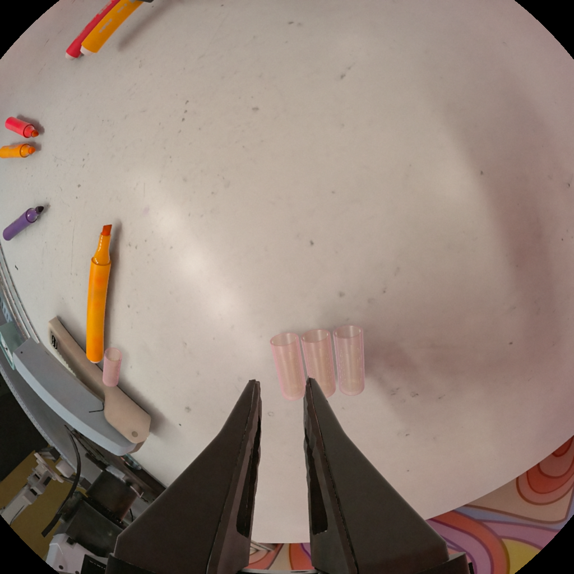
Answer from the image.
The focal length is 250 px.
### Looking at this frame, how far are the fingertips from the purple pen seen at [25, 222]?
271 mm

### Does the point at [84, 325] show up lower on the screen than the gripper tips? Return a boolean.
false

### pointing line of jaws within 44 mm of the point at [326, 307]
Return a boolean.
true

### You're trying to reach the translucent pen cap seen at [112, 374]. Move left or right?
left

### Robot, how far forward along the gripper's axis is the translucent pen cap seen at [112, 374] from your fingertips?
42 mm

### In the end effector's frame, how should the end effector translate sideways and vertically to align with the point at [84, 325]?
left: 179 mm / down: 31 mm

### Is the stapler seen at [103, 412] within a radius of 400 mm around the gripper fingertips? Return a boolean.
true

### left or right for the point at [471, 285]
right

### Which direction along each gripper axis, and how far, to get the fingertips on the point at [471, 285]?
right: 102 mm / up: 31 mm / forward: 33 mm

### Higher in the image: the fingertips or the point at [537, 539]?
the fingertips

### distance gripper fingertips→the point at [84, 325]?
194 mm

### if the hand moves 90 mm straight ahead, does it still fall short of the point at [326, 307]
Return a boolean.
false

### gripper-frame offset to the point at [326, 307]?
right: 23 mm / up: 12 mm / forward: 43 mm

